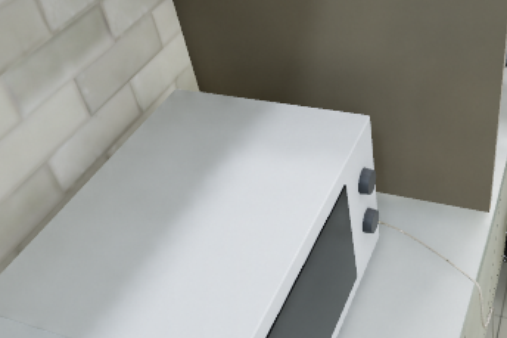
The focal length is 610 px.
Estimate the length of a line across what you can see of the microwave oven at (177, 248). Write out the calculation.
Physical size ≈ 43.7 cm
Edges: (68, 202), (343, 319)
Size in pixels = √((343 - 68)² + (319 - 202)²) = 299 px
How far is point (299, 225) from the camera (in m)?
0.78
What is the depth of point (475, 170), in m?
1.10
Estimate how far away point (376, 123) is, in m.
1.11
